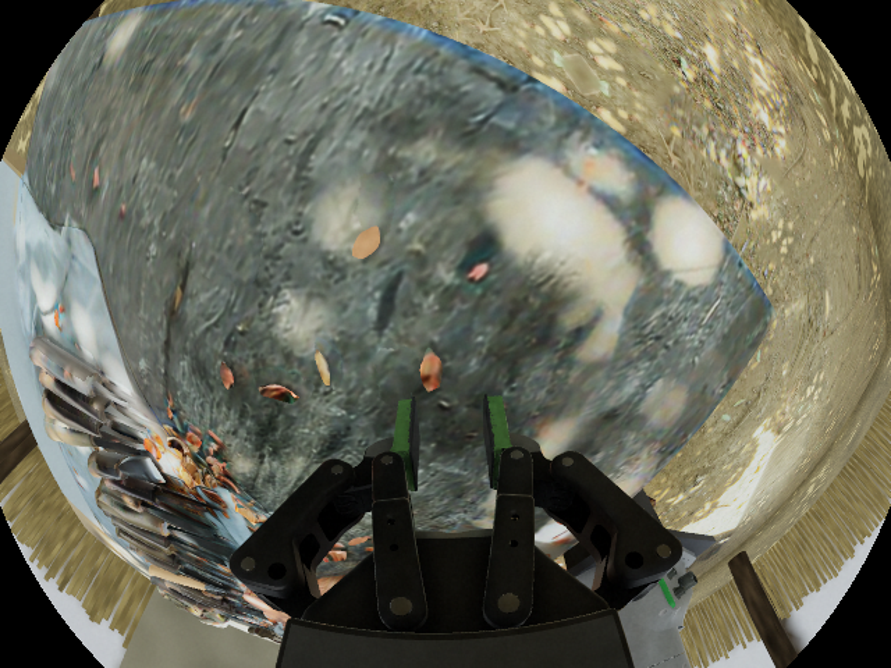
the wood chip near (x=433, y=380) forward offset from the fingertips along the gripper's axis: 2.9 cm
sideways offset of the wood chip near (x=433, y=380) from fingertips: 1.0 cm to the left
Own-frame vertical TCP shift toward pixel (x=159, y=489): down
pixel (x=125, y=430) horizontal side vs hand: left
claw tip to pixel (x=694, y=542) distance: 42.3 cm
